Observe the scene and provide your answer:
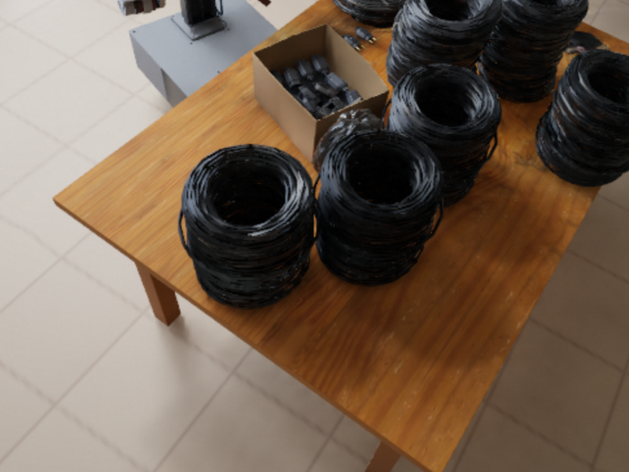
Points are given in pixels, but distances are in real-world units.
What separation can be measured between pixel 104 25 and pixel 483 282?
260.8cm

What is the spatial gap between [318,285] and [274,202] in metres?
0.240

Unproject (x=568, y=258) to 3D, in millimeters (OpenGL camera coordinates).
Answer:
(1125, -102, -2540)

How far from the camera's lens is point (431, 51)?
5.539 ft

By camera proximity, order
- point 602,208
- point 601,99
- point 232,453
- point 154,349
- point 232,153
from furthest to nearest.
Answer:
point 602,208 > point 154,349 > point 232,453 > point 601,99 > point 232,153

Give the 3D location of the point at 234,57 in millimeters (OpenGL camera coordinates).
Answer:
(-345, 770, -2569)

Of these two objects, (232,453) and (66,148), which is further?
(66,148)

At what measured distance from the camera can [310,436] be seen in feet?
6.808

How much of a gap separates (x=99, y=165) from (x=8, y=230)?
3.346 feet

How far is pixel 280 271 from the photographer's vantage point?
131.8 centimetres

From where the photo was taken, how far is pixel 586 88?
61.22 inches

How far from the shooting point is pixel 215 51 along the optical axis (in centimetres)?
258.5

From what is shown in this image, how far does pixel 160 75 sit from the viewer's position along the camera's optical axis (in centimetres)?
256.9

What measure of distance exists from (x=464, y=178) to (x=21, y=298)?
1.722 m

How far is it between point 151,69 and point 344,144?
1553 millimetres

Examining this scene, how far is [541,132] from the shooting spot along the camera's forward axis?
5.727 ft

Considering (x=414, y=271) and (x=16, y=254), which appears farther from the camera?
(x=16, y=254)

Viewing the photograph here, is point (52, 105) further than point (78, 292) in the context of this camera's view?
Yes

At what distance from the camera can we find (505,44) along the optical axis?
1.818m

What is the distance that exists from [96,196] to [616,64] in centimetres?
151.1

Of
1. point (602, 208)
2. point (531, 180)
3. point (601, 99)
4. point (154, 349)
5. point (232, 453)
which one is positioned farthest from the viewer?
point (602, 208)

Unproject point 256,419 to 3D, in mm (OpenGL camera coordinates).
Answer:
(-201, -640, -2100)

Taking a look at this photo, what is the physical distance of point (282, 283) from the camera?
4.624 feet
